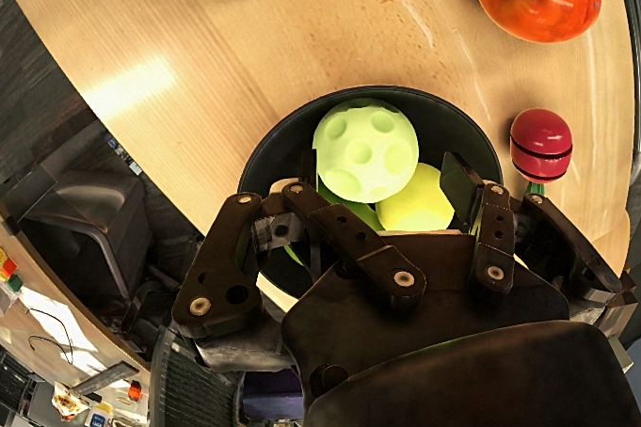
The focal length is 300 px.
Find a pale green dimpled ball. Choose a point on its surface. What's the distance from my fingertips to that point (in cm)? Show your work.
Where the fingertips would meet: pixel (378, 161), depth: about 15.9 cm
Pale green dimpled ball: pixel (354, 150), depth: about 15.1 cm
Forward = object depth - fingertip depth = 15.1 - 15.9 = -0.8 cm
Right of the fingertips: about -1.3 cm
Down from the fingertips: about -0.3 cm
Straight-line distance = sqrt(forward^2 + right^2 + down^2) = sqrt((-0.8)^2 + (-1.3)^2 + (-0.3)^2) = 1.6 cm
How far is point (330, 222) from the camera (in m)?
0.087
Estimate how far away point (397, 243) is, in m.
0.090
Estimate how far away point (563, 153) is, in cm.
16.8
